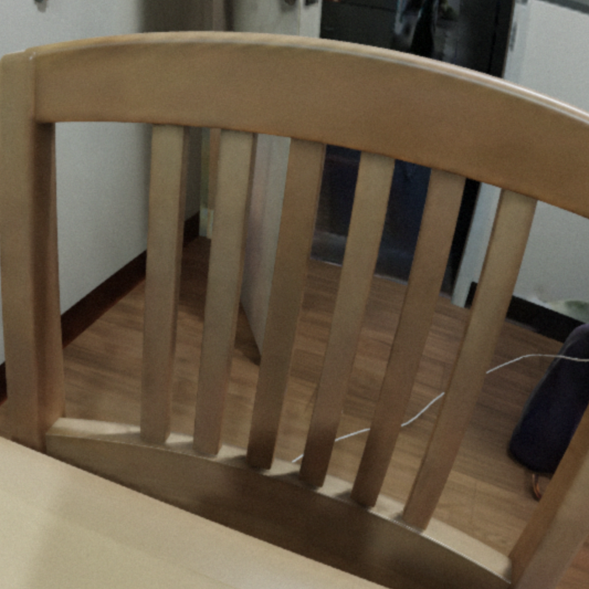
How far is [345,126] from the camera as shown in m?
0.361

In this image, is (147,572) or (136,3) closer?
(147,572)

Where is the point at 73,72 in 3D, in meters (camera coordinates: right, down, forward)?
(-0.137, -0.158, 0.359)

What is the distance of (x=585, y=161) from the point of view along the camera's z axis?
318 millimetres

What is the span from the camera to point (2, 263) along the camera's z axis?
399 millimetres

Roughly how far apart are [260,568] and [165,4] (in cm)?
180.3

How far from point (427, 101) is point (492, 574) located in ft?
1.094

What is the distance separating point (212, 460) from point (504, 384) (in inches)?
55.46

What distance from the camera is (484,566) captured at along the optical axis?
400 mm

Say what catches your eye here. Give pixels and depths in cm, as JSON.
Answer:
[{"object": "chair", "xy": [306, 508], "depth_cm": 44.9}]

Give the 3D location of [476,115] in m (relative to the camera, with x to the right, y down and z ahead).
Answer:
(0.112, -0.112, 0.337)

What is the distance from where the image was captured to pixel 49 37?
1167mm

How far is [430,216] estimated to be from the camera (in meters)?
0.366

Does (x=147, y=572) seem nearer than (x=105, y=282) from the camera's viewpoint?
Yes

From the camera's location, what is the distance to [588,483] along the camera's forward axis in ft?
1.131

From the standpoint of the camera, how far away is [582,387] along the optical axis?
1304 millimetres

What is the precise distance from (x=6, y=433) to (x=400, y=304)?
4.368ft
